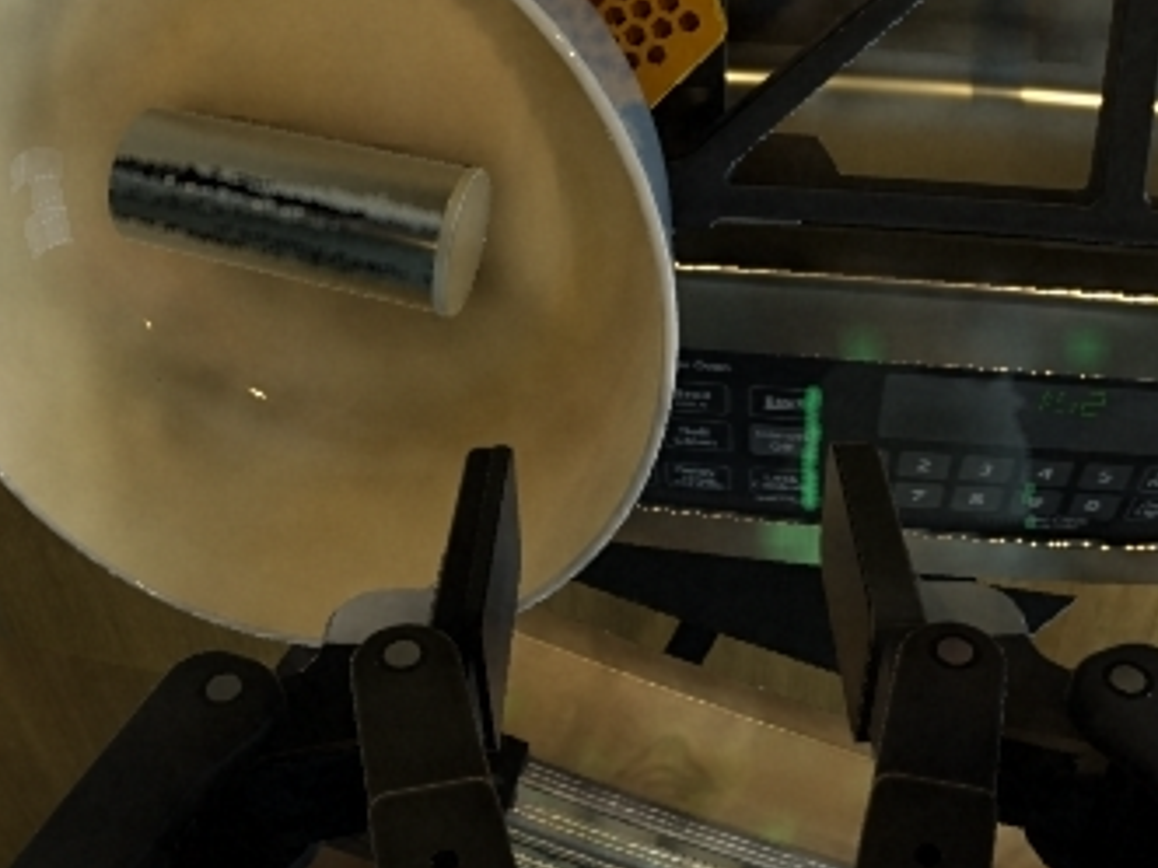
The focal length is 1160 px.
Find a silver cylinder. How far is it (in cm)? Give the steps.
Location: (306, 236)
Edges: (281, 275), (314, 137)
Span in the image = sqrt((314 - 281)**2 + (275 - 137)**2) = 142 px
Actual span ~ 3.1 cm
Distance from the camera = focal length * actual span / span in the image = 1160 * 3.1 / 142 = 25.3 cm
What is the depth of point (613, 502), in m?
0.224
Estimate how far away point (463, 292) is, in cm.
25.5
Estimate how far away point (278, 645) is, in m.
1.795
